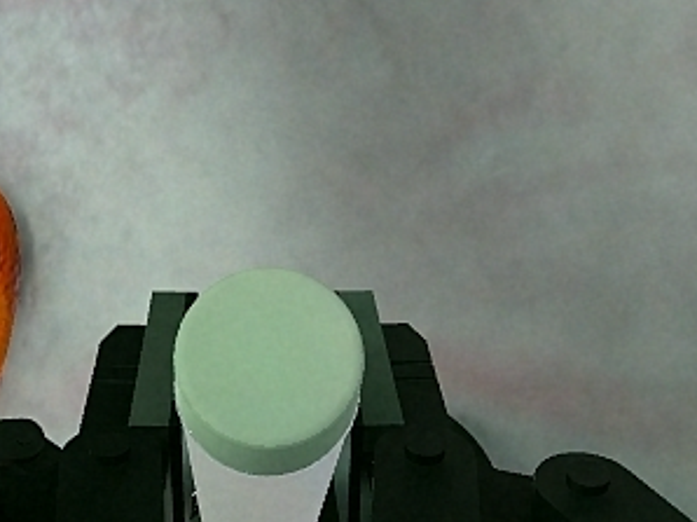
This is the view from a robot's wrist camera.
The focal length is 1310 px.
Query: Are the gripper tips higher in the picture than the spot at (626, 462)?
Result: Yes.
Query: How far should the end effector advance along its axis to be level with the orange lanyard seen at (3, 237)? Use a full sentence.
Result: The forward distance from the fingertips along the gripper's pointing direction to the orange lanyard seen at (3, 237) is 0.296 metres.
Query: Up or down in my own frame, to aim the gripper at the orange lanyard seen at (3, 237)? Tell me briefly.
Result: Shift down.
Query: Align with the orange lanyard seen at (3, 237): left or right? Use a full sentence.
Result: To line up with the orange lanyard seen at (3, 237), the gripper must shift left.
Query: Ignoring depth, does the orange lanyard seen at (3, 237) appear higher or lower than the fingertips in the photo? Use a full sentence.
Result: The orange lanyard seen at (3, 237) is higher in the photo.
